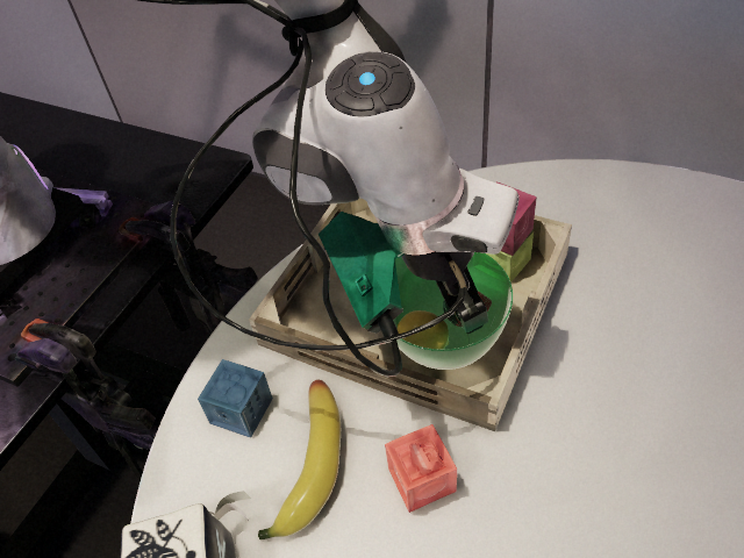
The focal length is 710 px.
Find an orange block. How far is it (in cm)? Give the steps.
Pixel: (429, 473)
Edges: (406, 433), (436, 499)
Span in pixels = √((436 − 406)² + (499 − 433)²) = 72 px
True span ≈ 7.5 cm
Depth = focal length × true span ÷ span in pixels = 710 × 7.5 ÷ 72 = 74.0 cm
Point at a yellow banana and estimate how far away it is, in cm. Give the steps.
Pixel: (291, 521)
Edges: (286, 535), (334, 399)
Span in pixels = √((334 − 286)² + (535 − 399)²) = 144 px
True span ≈ 14.8 cm
Depth = focal length × true span ÷ span in pixels = 710 × 14.8 ÷ 144 = 73.0 cm
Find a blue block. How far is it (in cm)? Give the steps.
Pixel: (227, 403)
Edges: (207, 383), (264, 412)
Span in pixels = √((264 − 207)² + (412 − 383)²) = 64 px
True span ≈ 7.4 cm
Depth = focal length × true span ÷ span in pixels = 710 × 7.4 ÷ 64 = 82.1 cm
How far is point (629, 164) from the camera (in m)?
1.019
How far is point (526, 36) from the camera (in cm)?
148.1
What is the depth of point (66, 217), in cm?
93.9
